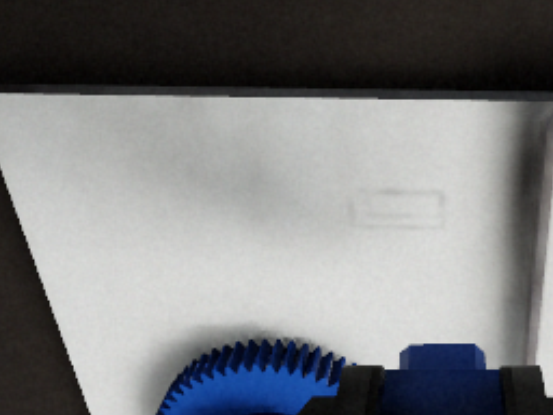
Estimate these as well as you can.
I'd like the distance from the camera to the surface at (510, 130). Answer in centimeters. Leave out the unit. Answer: 13.7
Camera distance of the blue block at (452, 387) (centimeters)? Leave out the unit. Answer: 11.6
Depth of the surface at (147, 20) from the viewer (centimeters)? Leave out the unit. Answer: 15.3
